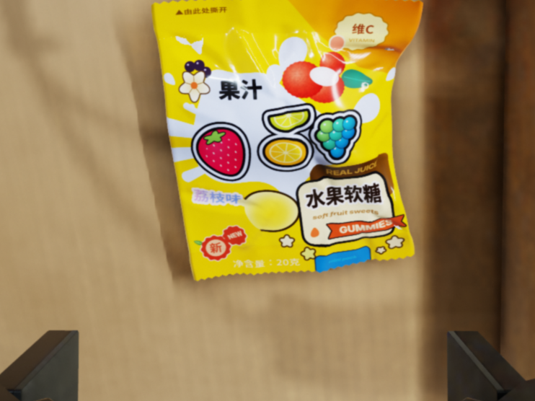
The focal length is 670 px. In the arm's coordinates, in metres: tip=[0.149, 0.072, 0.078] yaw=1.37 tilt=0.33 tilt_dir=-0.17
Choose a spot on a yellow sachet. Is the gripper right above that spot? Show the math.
Yellow sachet: at (279, 121)
Going straight down, the gripper lands at: (265, 218)
Offset right in the image ≈ 0.005 m
Offset up in the image ≈ 0.040 m
Image right, in the arm's axes = (cos(yaw), sin(yaw)) = (cos(1.37), sin(1.37)) = (0.199, 0.980)
Image up, in the arm's axes = (-sin(yaw), cos(yaw)) = (-0.980, 0.199)
Move = offset right * image right + offset up * image up = 0.005 * (0.199, 0.980) + 0.040 * (-0.980, 0.199) = (-0.038, 0.013) m
Goal = tip + move = (0.149, 0.072) + (-0.038, 0.013) = (0.111, 0.085) m
Length of the move = sqrt((-0.038)^2 + 0.013^2) = 0.040 m
Lined up (within 0.02 m)? 0.040 >= 0.02, so no
